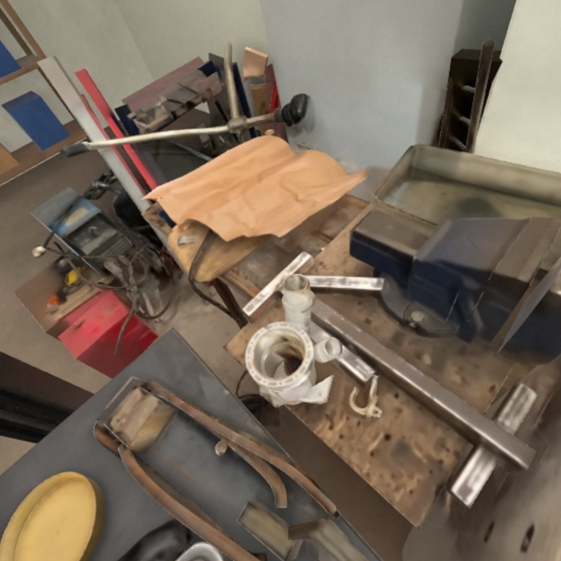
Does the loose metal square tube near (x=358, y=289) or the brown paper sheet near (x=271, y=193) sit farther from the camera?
The brown paper sheet.
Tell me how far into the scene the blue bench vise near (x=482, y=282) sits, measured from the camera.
Approx. 0.301 metres.
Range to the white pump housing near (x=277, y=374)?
Approx. 0.401 metres.
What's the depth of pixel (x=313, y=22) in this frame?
Approx. 0.709 metres.
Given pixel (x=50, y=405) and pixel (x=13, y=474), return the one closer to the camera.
Pixel (x=13, y=474).
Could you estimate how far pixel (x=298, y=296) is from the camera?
Approx. 0.335 metres.
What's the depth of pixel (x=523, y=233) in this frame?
Approx. 0.303 metres.
